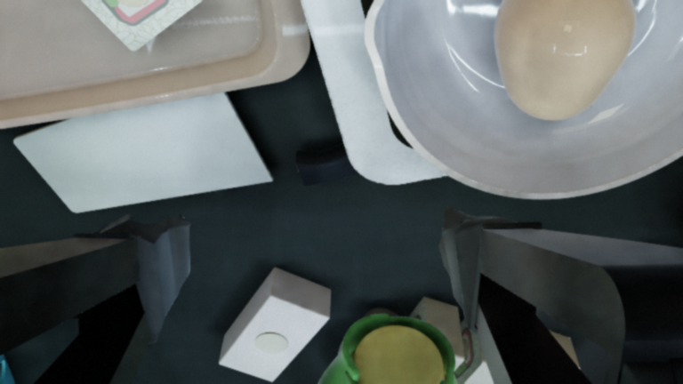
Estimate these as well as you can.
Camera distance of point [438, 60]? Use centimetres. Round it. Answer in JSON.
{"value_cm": 21}
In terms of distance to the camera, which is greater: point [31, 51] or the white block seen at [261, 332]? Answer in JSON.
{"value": "white block seen at [261, 332]"}
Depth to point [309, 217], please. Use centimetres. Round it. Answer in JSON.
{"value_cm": 31}
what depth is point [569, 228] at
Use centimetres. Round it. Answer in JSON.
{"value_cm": 31}
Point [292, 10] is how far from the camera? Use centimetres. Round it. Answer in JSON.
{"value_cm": 23}
